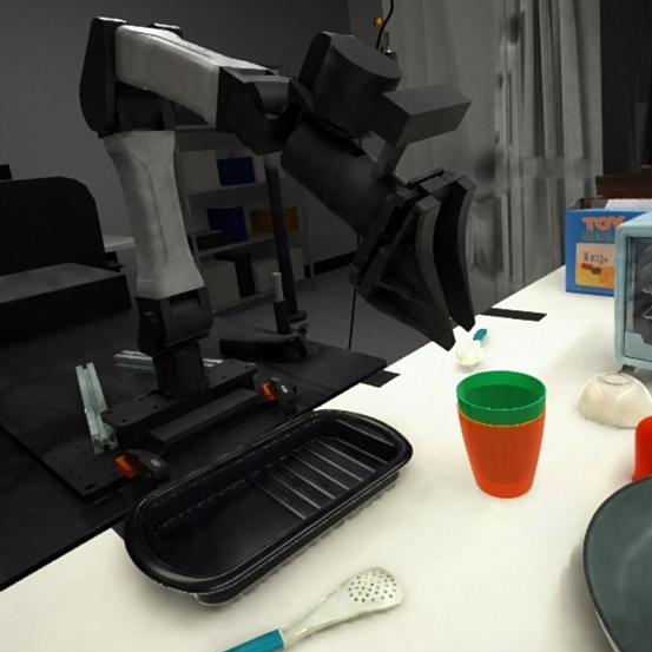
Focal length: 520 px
How much distance separates the camera from the green cup at [492, 394]? (Unit: centimetres) 49.8 centimeters
What is the true length of the black tray at [166, 538], not its size in pixels? (Unit: centimetres) 25.2 centimeters
